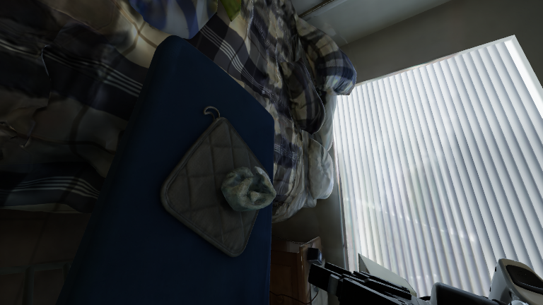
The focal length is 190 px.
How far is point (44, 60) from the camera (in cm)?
30.9
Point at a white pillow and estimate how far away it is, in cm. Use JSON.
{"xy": [317, 176], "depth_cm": 120.4}
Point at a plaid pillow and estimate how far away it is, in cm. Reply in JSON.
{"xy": [302, 109], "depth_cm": 117.3}
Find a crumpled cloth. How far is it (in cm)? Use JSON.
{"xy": [238, 190], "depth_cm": 31.1}
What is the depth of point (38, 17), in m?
0.293
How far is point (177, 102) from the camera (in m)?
0.315
